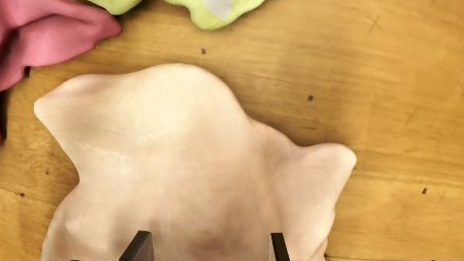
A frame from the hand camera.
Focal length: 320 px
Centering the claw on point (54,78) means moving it 14.8 cm left and 10.0 cm up.
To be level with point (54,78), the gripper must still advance 8.6 cm.
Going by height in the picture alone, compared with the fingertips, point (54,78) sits higher.
